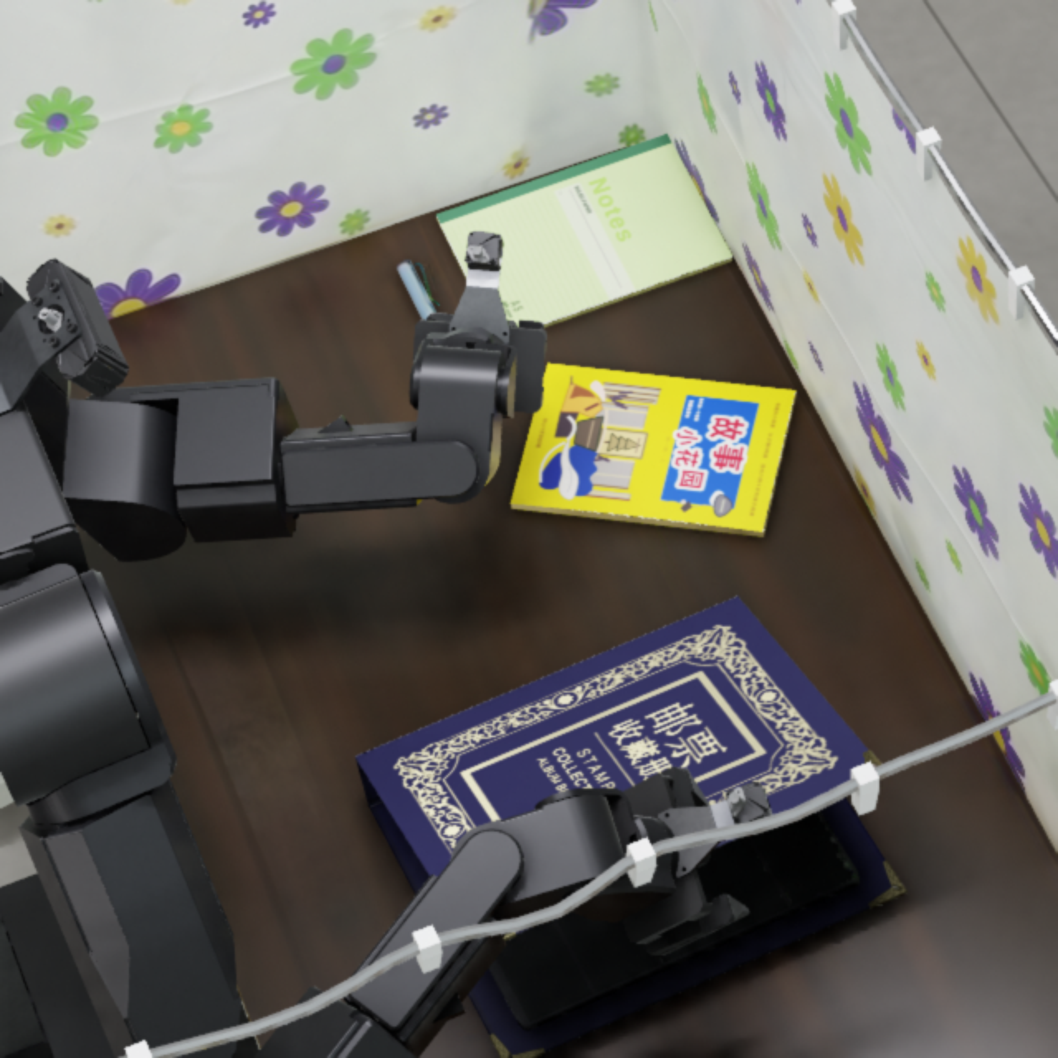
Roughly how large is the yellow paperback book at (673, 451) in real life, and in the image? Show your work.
True size ~ 20.6 cm
Edges: (527, 435), (780, 463)
Size in the image = sqrt((780 - 527)**2 + (463 - 435)**2) = 255 px
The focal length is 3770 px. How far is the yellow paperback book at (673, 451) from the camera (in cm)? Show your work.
Depth = focal length * true size / size in the image = 3770 * 20.6 / 255 = 304.6 cm
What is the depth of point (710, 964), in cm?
276.4
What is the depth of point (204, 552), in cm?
302.1
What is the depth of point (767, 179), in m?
2.85
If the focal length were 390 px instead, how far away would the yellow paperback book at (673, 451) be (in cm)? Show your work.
Depth = focal length * true size / size in the image = 390 * 20.6 / 255 = 31.5 cm
